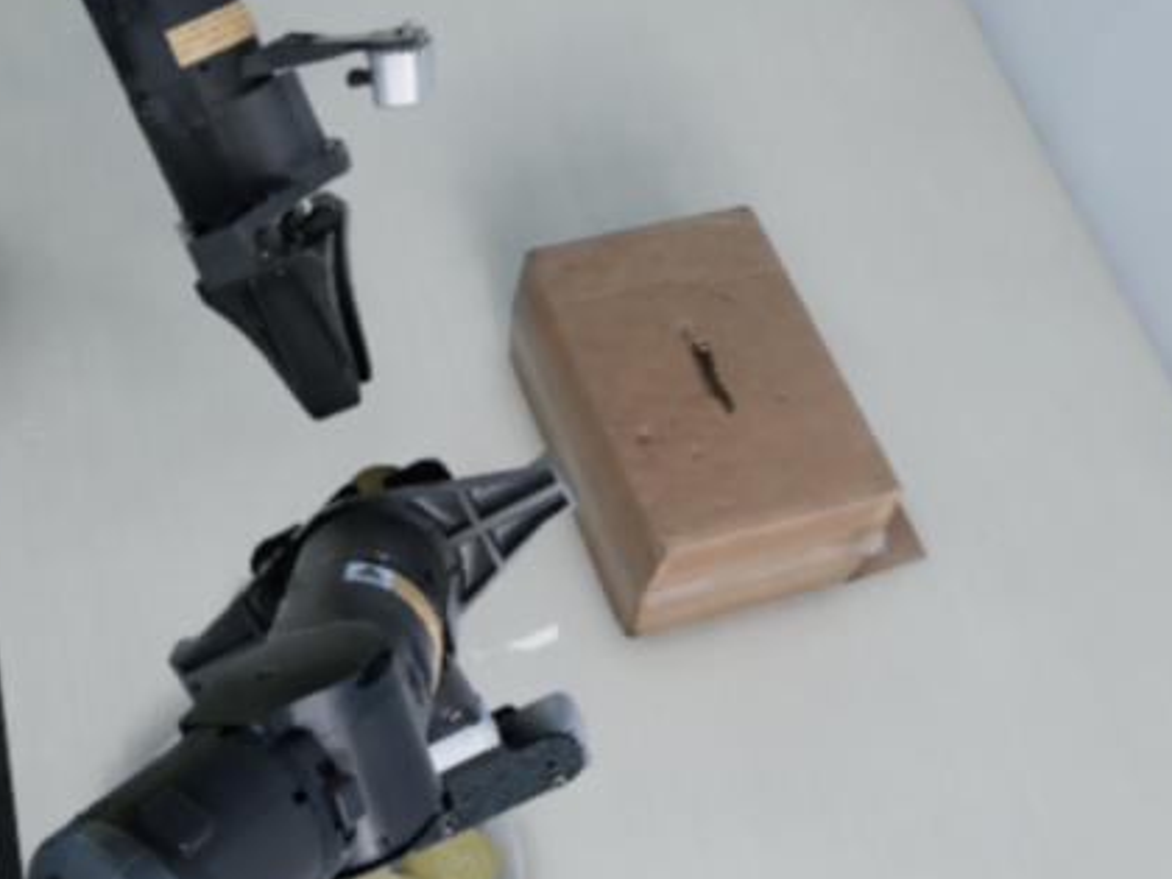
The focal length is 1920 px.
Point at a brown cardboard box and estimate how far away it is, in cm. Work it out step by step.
Pixel: (724, 372)
Edge pixels: (626, 229), (777, 599)
Apparent span = √((777 - 626)² + (599 - 229)²) = 400 px
Physical span ≈ 21.5 cm
Depth = focal length × physical span / apparent span = 1920 × 21.5 / 400 = 103.2 cm
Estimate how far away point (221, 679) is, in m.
0.56
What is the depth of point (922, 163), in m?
1.24
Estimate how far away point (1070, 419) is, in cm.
113.5
